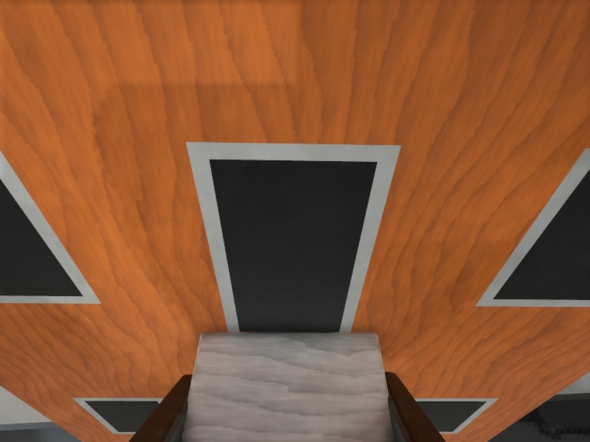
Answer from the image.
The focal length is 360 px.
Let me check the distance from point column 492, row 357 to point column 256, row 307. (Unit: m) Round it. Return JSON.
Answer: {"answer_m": 0.07}
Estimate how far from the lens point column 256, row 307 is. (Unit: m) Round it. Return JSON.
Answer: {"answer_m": 0.08}
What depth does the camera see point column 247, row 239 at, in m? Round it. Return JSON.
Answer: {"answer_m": 0.07}
